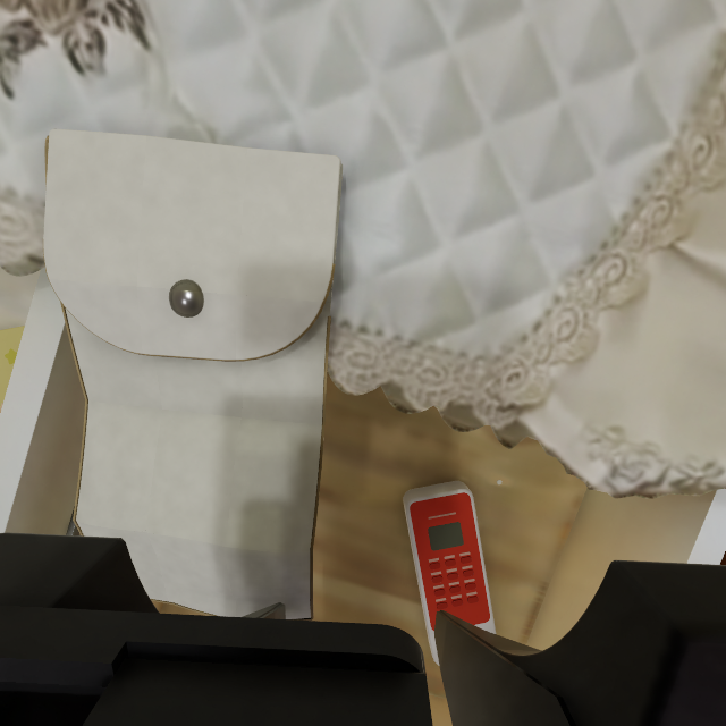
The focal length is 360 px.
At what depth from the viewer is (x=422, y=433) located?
0.270 metres

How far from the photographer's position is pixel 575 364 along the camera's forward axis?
13.4cm

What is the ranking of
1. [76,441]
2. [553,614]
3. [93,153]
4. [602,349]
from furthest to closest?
1. [553,614]
2. [76,441]
3. [602,349]
4. [93,153]

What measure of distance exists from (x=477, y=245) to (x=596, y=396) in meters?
0.073

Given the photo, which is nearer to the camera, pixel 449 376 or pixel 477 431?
pixel 449 376

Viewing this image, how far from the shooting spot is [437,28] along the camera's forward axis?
0.407 feet

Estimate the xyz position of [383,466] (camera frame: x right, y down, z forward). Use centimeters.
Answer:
(1.6, 7.8, 27.1)

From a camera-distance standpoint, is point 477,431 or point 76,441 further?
point 477,431

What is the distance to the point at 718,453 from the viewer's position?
13.3cm

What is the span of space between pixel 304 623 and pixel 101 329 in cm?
12.0

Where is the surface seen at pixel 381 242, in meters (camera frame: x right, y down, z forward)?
(0.007, -0.043, 0.129)

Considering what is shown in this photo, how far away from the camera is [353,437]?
0.882 feet

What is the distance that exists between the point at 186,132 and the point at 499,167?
11.0 cm

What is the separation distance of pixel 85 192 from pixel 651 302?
19.8 cm

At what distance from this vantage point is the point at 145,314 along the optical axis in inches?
4.57

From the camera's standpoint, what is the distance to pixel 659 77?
0.417 feet

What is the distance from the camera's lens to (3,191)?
0.408 ft

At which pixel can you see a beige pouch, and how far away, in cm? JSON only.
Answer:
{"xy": [174, 277], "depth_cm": 11.4}
